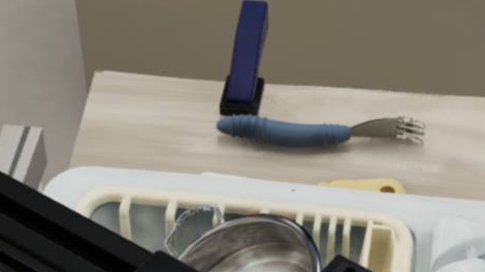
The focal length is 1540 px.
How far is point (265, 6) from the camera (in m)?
1.054
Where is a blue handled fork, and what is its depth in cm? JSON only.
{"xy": [291, 135], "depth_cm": 99.2}
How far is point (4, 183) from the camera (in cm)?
46.4
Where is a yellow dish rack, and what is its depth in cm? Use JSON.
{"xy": [390, 247], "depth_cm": 83.7}
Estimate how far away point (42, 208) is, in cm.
45.5
